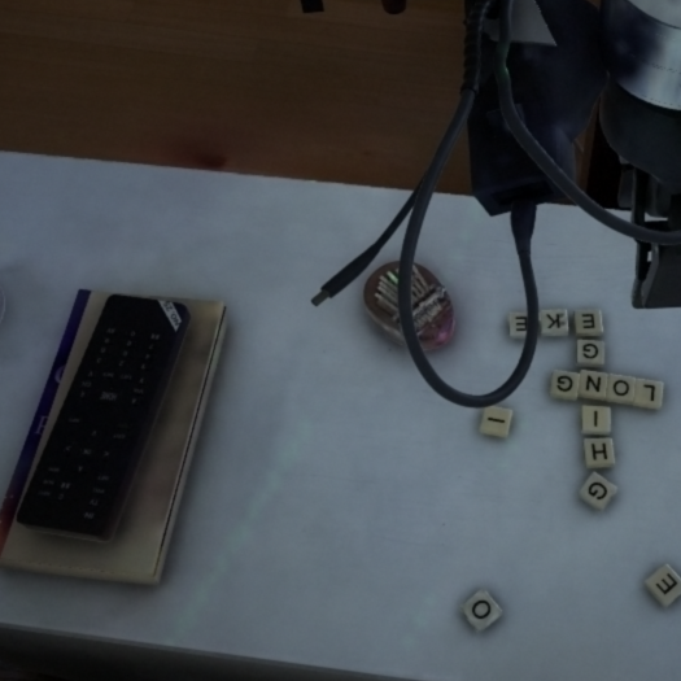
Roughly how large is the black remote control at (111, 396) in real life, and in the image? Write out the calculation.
Real size ≈ 16.2 cm
Edges: (61, 535), (148, 298)
Apparent size = √((148 − 61)² + (535 − 298)²) = 252 px
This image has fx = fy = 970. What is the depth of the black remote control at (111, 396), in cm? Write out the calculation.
Depth = focal length × real size ÷ apparent size = 970 × 16.2 ÷ 252 = 62.4 cm
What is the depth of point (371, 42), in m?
1.676
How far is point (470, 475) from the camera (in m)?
0.639
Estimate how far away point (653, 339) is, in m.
0.684
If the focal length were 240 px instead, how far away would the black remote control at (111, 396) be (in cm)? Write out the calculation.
Depth = focal length × real size ÷ apparent size = 240 × 16.2 ÷ 252 = 15.4 cm
